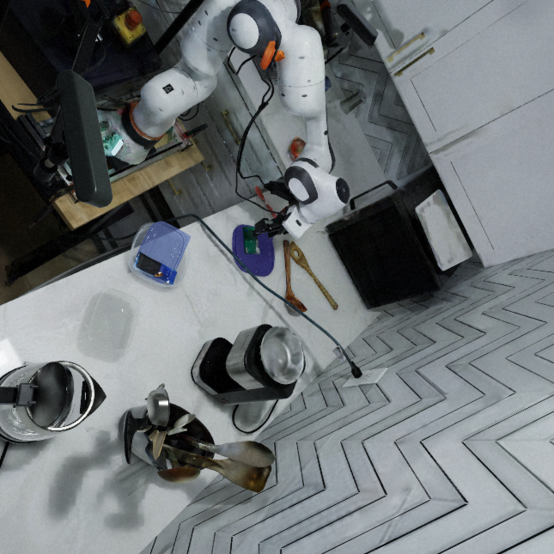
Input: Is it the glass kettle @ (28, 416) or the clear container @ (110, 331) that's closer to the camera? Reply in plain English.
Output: The glass kettle, by the look of it.
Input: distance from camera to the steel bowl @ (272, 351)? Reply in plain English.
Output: Maybe 112.3 cm.
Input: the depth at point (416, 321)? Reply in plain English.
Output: 158.4 cm from the camera.
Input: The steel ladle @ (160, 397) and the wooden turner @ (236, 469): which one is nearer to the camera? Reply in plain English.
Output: The steel ladle, by the look of it.
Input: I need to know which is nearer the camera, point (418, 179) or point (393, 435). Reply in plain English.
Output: Point (393, 435) is closest.
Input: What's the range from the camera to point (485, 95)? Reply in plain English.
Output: The depth is 153.4 cm.
